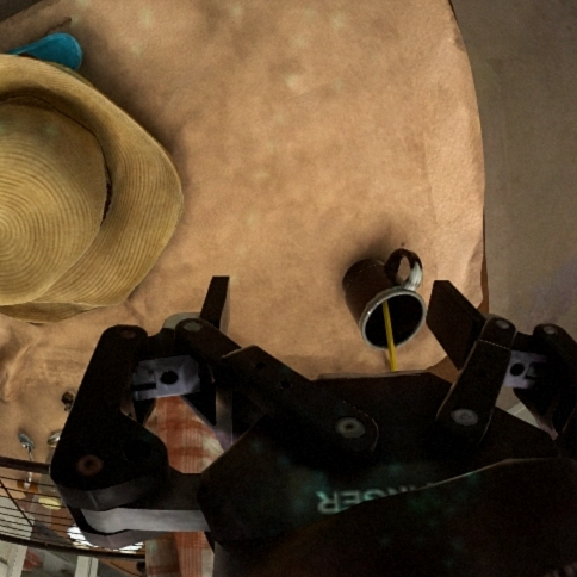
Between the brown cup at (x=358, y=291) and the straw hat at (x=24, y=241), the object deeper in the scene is the brown cup.
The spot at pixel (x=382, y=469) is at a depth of 2.8 inches.
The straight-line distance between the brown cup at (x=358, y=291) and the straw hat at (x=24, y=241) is 12.8 inches.
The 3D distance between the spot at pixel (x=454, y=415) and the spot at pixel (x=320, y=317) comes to 16.2 inches.
